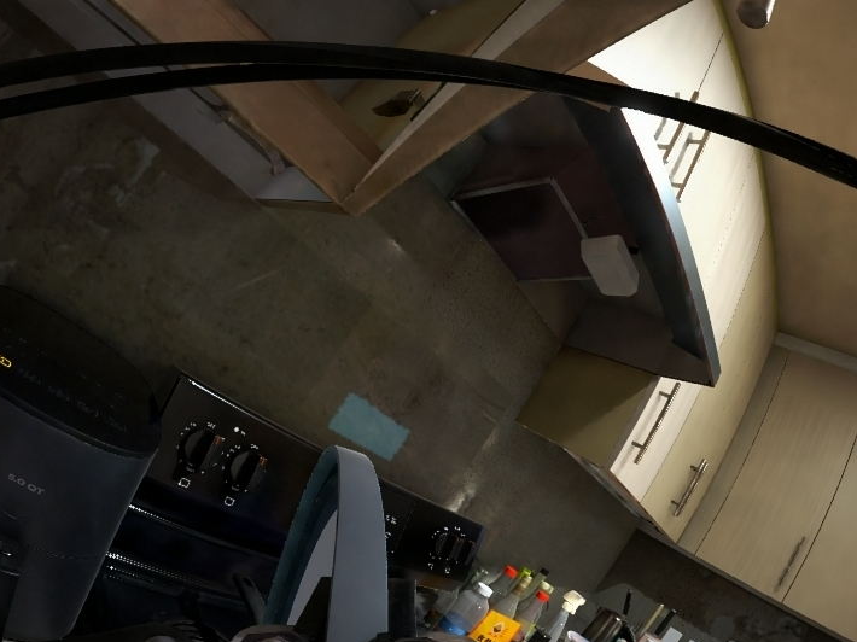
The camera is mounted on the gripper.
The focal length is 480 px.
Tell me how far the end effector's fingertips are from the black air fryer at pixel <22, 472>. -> The fingertips are 0.376 m from the black air fryer at pixel <22, 472>.
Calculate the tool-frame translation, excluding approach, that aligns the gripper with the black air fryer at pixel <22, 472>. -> To center the black air fryer at pixel <22, 472> on the tool axis, the gripper moves 0.320 m left and 0.013 m down.
